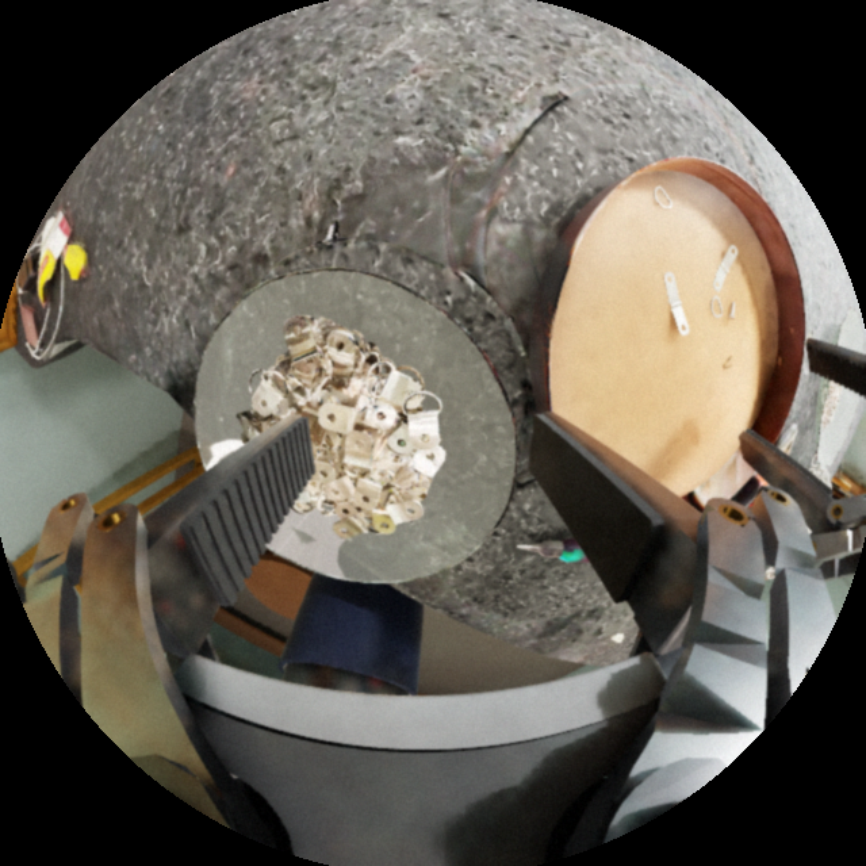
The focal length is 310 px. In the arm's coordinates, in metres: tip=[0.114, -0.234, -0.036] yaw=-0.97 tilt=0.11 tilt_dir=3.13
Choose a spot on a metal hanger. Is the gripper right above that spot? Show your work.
Metal hanger: pixel (421, 426)
Spot straight below the gripper: (428, 394)
Offset right in the picture ≈ -0.002 m
Offset up in the picture ≈ -0.012 m
Picture right, in the arm's axes = (cos(yaw), sin(yaw)) = (cos(-0.97), sin(-0.97)) = (0.565, -0.825)
Picture up, in the arm's axes = (-sin(yaw), cos(yaw)) = (0.825, 0.565)
Move = offset right · picture right + offset up · picture up = -0.002 · (0.565, -0.825) + (-0.012) · (0.825, 0.565) = (-0.011, -0.005) m
Target = tip + move = (0.114, -0.234) + (-0.011, -0.005) = (0.103, -0.239) m
Distance to move = √((-0.011)² + (-0.005)²) = 0.012 m
Lined up (within 0.02 m)? 0.012 < 0.02, so yes
